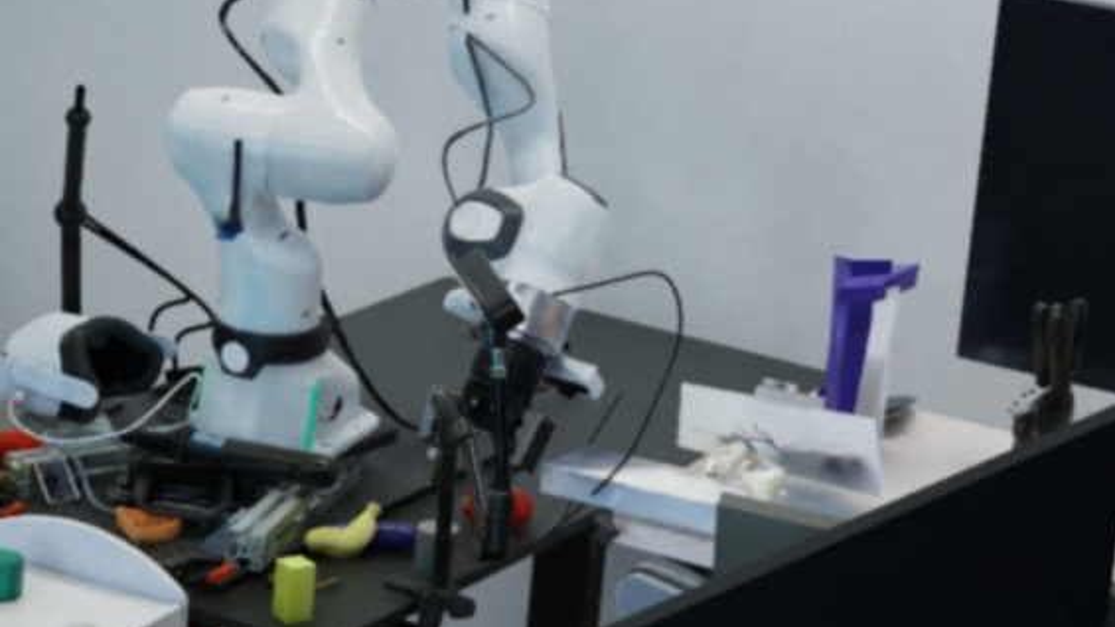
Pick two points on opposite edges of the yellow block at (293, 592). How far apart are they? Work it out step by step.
True size ≈ 6.8 cm
Endpoints: (291, 623), (296, 556)
Size in pixels = √((296 − 291)² + (623 − 556)²) = 67 px
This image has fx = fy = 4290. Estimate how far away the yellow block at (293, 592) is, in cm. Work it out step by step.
Depth = focal length × true size / size in pixels = 4290 × 6.8 / 67 = 435.4 cm
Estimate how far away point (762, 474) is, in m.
4.362
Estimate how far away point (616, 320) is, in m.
5.466
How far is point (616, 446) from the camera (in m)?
4.983
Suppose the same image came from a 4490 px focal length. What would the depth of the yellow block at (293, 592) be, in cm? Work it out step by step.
Depth = focal length × true size / size in pixels = 4490 × 6.8 / 67 = 455.7 cm
